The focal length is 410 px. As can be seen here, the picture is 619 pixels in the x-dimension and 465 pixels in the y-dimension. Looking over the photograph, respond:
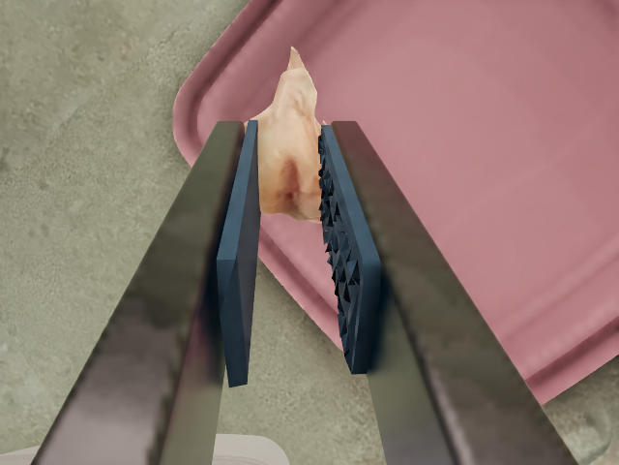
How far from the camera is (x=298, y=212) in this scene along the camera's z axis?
93 mm

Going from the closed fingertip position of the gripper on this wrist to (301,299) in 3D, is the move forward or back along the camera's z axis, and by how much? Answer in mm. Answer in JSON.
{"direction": "forward", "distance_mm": 54}

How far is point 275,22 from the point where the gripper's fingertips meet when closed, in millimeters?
87

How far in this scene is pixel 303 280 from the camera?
5.98 inches

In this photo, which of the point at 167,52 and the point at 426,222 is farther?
the point at 167,52

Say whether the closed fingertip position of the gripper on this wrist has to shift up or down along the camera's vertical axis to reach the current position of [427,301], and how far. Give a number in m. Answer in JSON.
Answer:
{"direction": "down", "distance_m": 0.022}

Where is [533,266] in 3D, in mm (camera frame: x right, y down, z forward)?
(81, 12, 146)

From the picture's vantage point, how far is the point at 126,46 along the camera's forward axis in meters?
0.180

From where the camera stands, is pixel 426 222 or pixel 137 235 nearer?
pixel 426 222

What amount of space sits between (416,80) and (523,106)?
0.039 metres

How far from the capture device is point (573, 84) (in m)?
0.144

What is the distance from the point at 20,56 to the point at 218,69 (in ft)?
0.349

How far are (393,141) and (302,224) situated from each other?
0.047 m

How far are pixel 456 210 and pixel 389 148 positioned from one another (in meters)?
0.034

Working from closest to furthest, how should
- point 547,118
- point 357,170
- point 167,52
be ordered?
point 357,170
point 547,118
point 167,52

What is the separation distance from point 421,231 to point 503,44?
0.438ft

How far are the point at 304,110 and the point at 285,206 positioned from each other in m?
0.021

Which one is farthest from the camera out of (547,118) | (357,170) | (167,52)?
(167,52)

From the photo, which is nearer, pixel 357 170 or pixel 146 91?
pixel 357 170

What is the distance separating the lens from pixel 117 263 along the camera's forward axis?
181mm

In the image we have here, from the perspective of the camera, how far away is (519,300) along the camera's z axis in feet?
0.482

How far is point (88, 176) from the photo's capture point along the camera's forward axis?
0.184 m

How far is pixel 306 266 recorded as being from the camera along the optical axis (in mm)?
150

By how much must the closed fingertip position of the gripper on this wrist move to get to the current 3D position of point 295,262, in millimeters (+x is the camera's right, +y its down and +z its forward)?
(0, 27, 58)

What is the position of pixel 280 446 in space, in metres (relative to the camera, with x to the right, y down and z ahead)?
(-0.012, 0.088, 0.167)

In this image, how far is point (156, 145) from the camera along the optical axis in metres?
0.177

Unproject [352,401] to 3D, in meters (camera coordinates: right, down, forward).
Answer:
(0.017, 0.067, 0.161)
